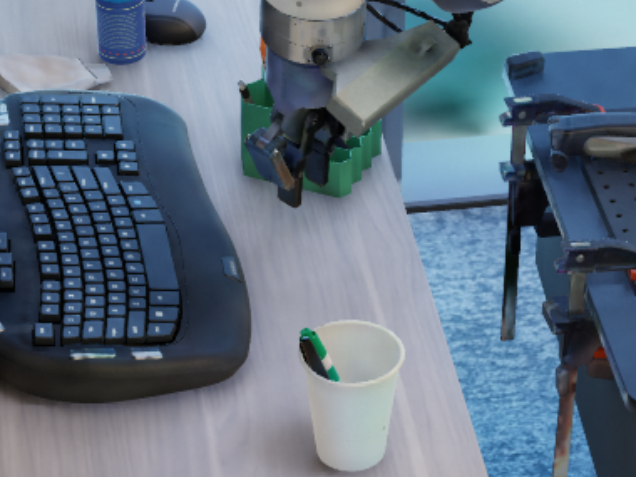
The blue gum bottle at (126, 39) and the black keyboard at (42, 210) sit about 0.4m from each other.
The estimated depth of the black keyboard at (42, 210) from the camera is 2.4m.
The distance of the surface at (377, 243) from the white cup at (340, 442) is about 0.3m.
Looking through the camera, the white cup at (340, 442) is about 2.2m away.
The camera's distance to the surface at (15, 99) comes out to 2.6m.
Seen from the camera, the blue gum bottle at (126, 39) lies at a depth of 2.7m.
